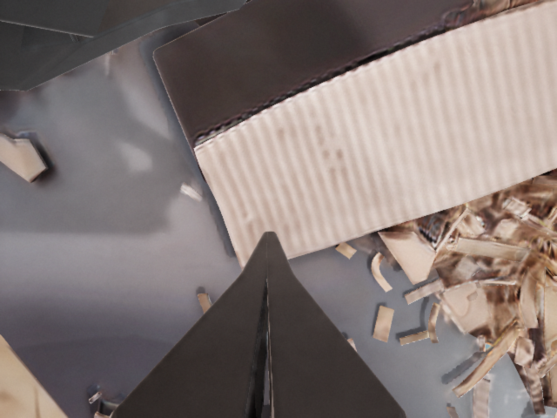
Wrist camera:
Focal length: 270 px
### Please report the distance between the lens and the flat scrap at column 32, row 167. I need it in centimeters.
15.1 cm

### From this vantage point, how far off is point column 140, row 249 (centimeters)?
15.7 cm

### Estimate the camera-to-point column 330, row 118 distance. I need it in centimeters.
13.8 cm

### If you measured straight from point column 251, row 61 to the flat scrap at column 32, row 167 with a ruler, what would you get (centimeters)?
13.4 cm

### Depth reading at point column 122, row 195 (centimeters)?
15.7 cm

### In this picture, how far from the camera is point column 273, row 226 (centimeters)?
14.6 cm

